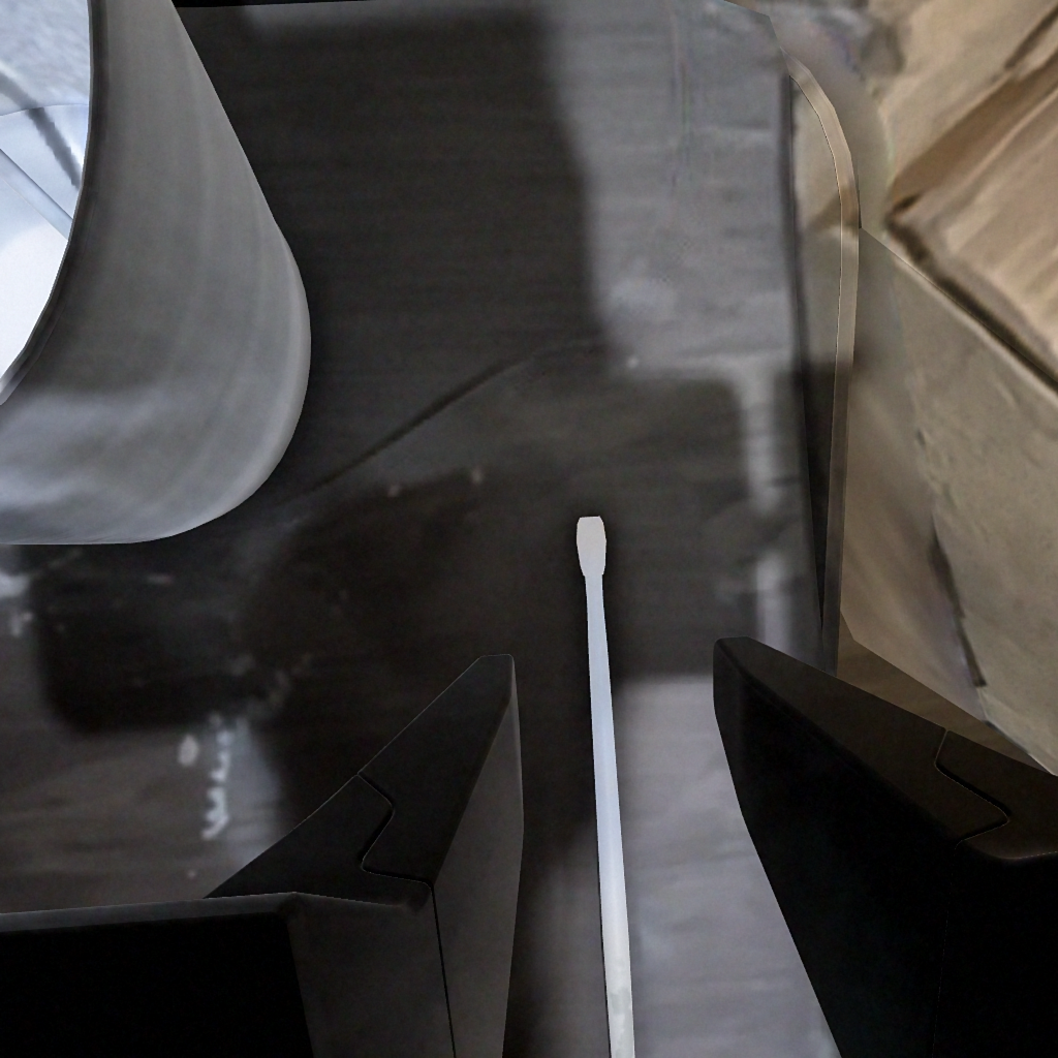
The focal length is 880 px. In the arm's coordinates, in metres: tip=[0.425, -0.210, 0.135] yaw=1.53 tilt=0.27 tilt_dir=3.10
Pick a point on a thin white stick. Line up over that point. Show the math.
Thin white stick: at (617, 1003)
Going straight down, the gripper lands at: (578, 596)
Error right in the image: about 0.003 m
Error up in the image: about -0.088 m
Image right, in the arm's axes = (cos(yaw), sin(yaw)) = (cos(1.53), sin(1.53)) = (0.041, 0.999)
Image up, in the arm's axes = (-sin(yaw), cos(yaw)) = (-0.999, 0.041)
Move = error right * image right + error up * image up = 0.003 * (0.041, 0.999) + (-0.088) * (-0.999, 0.041) = (0.088, -0.001) m
Goal = tip + move = (0.425, -0.210) + (0.088, -0.001) = (0.513, -0.211) m
Length of the move = sqrt(0.088^2 + (-0.001)^2) = 0.088 m
Lined up already (within 0.02 m)? 0.088 >= 0.02, so no
